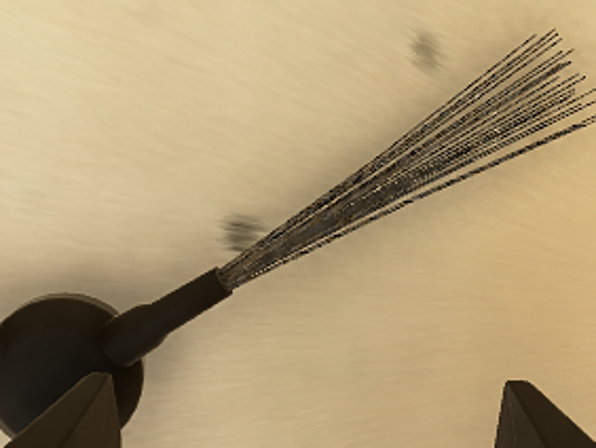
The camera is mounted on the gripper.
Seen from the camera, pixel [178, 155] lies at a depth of 5.5 in.
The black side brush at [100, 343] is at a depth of 5.1 in.
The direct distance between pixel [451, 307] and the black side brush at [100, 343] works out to 2.4 in.
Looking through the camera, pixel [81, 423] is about 3.8 in away.
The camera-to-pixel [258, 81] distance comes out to 5.4 in.
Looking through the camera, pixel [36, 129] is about 5.3 in away.
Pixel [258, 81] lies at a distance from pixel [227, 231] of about 1.0 in.
